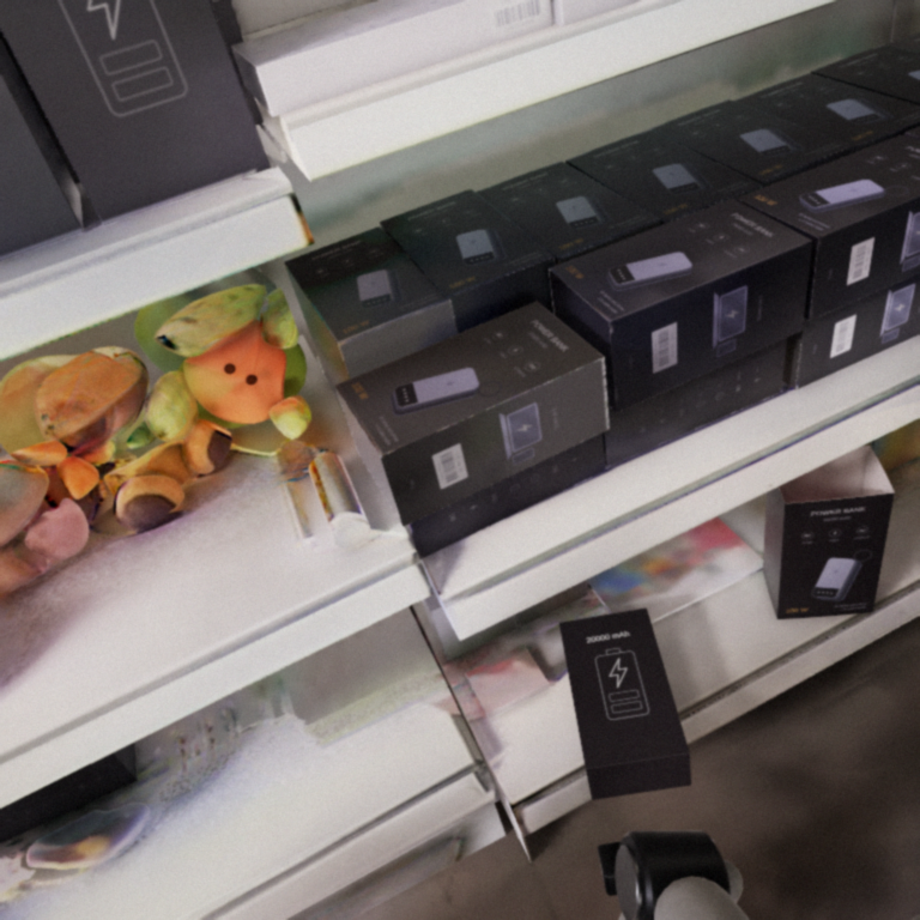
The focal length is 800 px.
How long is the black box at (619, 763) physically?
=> Approx. 18.2cm.
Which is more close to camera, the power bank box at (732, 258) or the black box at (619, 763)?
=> The power bank box.
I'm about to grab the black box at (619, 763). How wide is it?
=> Approx. 9.7cm.
